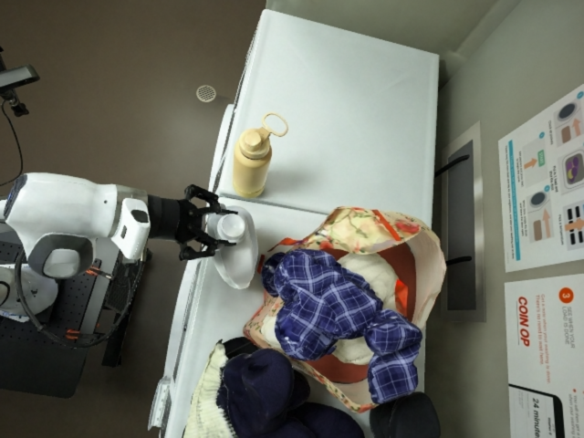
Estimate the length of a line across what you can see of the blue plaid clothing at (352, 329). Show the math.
True size ≈ 38.7 cm
Edge pixels: (261, 279), (413, 362)
Size in the image = sqrt((413 - 261)^2 + (362 - 279)^2) = 173 px
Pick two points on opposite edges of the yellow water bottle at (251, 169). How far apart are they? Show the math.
True size ≈ 8.5 cm
Edge pixels: (233, 166), (267, 173)
Size in the image = sqrt((267 - 233)^2 + (173 - 166)^2) = 35 px
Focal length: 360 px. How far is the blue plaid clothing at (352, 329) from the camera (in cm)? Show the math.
Distance = focal length * true size / size in the image = 360 * 38.7 / 173 = 80.5 cm
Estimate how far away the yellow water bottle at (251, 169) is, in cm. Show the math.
Distance = focal length * true size / size in the image = 360 * 8.5 / 35 = 87.4 cm
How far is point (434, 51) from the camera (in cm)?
133.9
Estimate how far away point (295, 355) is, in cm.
75.0
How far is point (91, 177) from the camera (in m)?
2.102
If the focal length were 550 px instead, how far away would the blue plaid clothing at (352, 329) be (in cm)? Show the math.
Distance = focal length * true size / size in the image = 550 * 38.7 / 173 = 123.0 cm
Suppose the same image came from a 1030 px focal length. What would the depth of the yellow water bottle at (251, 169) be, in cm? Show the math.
Distance = focal length * true size / size in the image = 1030 * 8.5 / 35 = 250.1 cm
